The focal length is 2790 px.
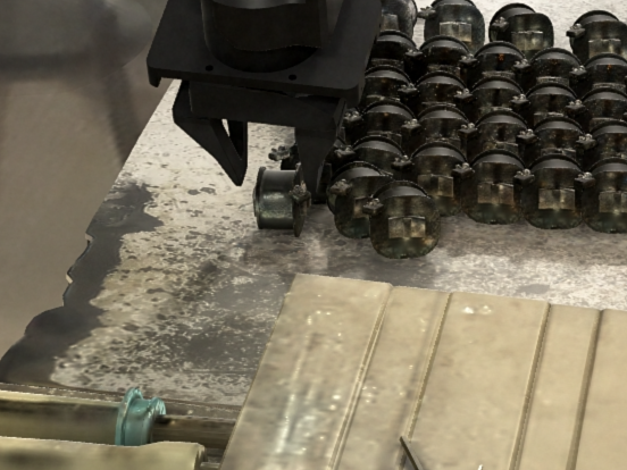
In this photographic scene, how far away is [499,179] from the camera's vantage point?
4.599 feet

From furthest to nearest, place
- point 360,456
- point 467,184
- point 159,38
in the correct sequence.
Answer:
point 467,184 > point 159,38 > point 360,456

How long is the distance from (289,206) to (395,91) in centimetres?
14.0

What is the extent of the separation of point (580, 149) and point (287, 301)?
1.227 ft

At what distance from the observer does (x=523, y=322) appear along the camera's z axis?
1.091 meters

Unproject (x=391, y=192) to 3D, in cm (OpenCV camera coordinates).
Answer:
(3.8, -2.1, 137.6)

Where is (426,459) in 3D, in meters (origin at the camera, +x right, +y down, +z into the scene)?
(0.041, 0.081, 1.005)

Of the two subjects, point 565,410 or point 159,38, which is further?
point 159,38

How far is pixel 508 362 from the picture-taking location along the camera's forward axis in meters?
1.065

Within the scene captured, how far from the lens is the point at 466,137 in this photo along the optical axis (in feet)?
4.713

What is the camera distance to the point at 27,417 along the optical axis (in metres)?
1.148

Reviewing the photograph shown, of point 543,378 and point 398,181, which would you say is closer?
point 543,378

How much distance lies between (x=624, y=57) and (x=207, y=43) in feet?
1.142

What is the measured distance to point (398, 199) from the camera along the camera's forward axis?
53.65 inches

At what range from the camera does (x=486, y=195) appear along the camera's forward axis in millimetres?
1402

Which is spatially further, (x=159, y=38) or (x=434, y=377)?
(x=159, y=38)

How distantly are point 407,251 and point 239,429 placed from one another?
36.5 cm

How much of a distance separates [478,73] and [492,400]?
51.0 centimetres

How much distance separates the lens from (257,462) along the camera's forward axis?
3.289 feet

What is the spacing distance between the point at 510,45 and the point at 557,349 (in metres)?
0.488

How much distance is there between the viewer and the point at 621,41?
157.3 cm

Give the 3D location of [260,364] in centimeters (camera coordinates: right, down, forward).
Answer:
(-2.0, 5.0, 106.2)

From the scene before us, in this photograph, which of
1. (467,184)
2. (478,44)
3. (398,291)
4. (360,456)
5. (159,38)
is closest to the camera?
(360,456)
